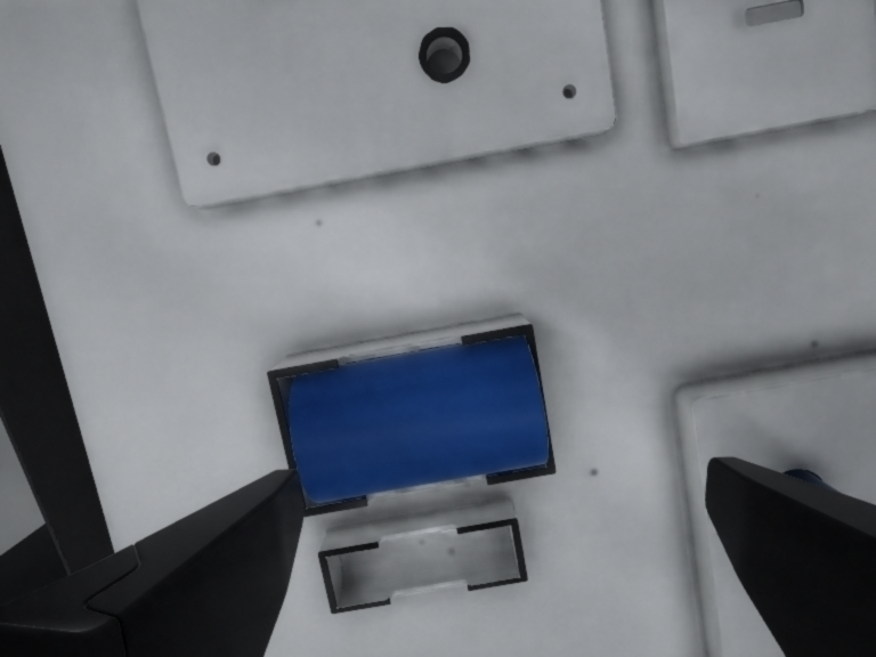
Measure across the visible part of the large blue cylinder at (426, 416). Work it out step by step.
Physical size: about 5.8 cm
Endpoints: (291, 440), (541, 397)
Size in pixels = sqrt((541 - 291)^2 + (440 - 397)^2) = 254 px
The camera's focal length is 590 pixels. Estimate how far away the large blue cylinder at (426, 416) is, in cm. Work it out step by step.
Distance = focal length * physical size / size in pixels = 590 * 5.8 / 254 = 13.5 cm
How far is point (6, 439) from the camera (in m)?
0.715
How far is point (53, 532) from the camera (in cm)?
17.9
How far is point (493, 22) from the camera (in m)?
0.144
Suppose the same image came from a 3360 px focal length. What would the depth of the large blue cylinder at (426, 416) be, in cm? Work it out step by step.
Distance = focal length * physical size / size in pixels = 3360 * 5.8 / 254 = 76.7 cm
